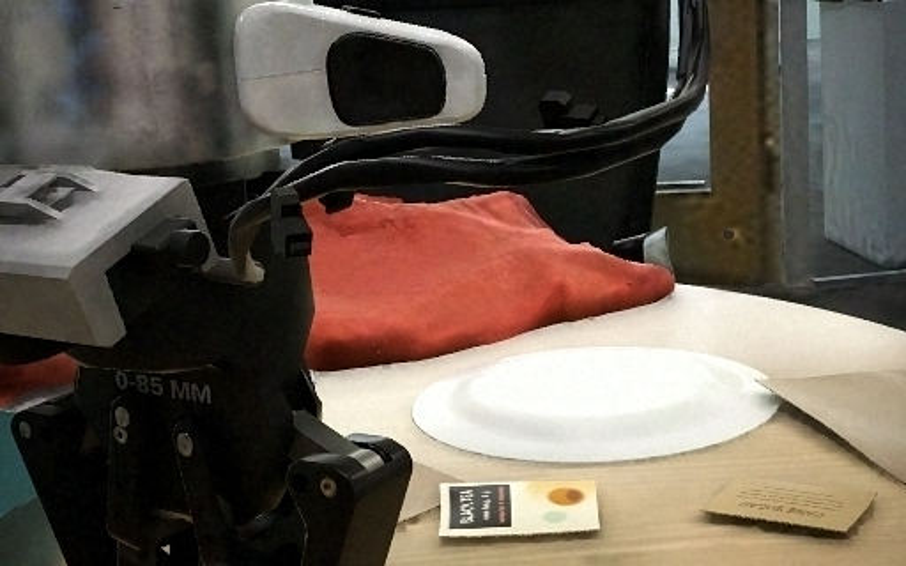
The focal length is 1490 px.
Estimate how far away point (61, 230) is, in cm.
30.8
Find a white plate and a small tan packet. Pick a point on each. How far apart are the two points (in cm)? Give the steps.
White plate: at (602, 407), depth ≈ 73.4 cm
Small tan packet: at (834, 517), depth ≈ 59.9 cm
Offset across the image ≈ 8.6 cm
Depth offset = 73.4 - 59.9 = 13.5 cm
Straight-line distance = √(offset across the image² + depth offset²) = √(8.6² + 13.5²) = 16.0 cm
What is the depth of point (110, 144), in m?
0.368
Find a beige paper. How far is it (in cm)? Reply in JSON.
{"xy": [875, 434], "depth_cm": 68.9}
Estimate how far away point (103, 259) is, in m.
0.299
